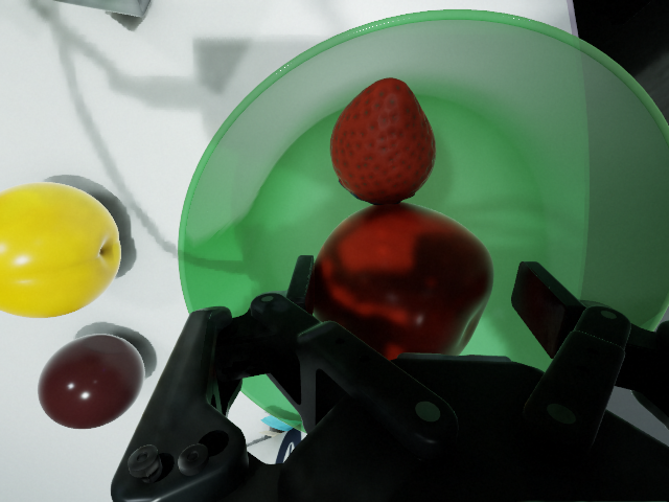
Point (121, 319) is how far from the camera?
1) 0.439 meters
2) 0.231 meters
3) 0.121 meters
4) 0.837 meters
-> 2) 0.231 meters
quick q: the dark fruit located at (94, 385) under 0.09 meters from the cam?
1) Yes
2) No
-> 2) No
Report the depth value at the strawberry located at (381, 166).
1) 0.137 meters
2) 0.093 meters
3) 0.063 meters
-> 1) 0.137 meters
